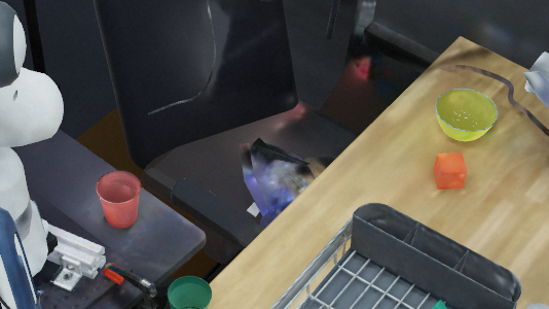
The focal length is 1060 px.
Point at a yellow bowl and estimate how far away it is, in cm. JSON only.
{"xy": [454, 105], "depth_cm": 217.7}
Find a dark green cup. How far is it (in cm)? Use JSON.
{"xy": [186, 294], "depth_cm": 183.4}
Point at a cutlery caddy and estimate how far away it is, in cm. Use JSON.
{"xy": [380, 235], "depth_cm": 179.1}
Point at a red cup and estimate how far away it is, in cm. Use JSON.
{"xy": [119, 193], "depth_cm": 194.8}
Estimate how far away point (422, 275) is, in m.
1.795
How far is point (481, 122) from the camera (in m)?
2.161
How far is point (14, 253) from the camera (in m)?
1.244
